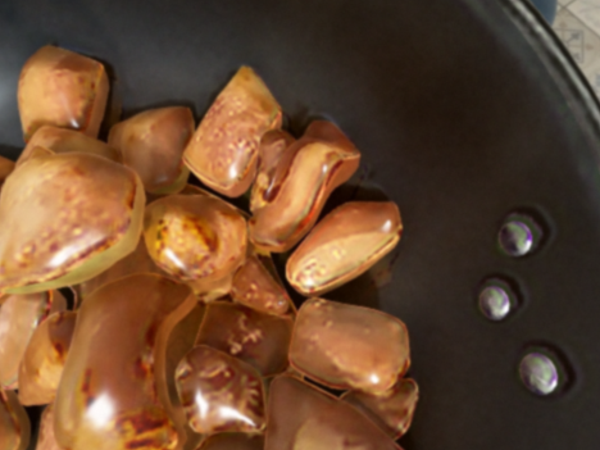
**Question:** Estimate the distance from the camera to the spot at column 191, row 382. No need to be exact. Reply in plain English.
**Answer:** Somewhere near 13cm.

**Question:** How far from the camera would you say the spot at column 209, row 101 is? No need to be exact. Reply in plain English.
**Answer:** I'd estimate 19cm.

**Question:** Let me know the depth of the spot at column 319, row 372. No need to be exact. Reply in plain English.
**Answer:** 12cm from the camera.

**Question:** the depth at the spot at column 536, row 73? No need to be exact. Reply in plain English.
**Answer:** 10cm from the camera.

**Question:** Does the gap between the lens and the spot at column 492, row 73 exceed 6cm?
**Answer:** Yes.

**Question:** Depth reading at the spot at column 32, row 177? No need to be exact. Reply in plain English.
**Answer:** Approximately 11cm.

**Question:** Checking: how far is the spot at column 514, row 9 from my camera right now? No need to be exact. Reply in plain English.
**Answer:** Maybe 10cm.

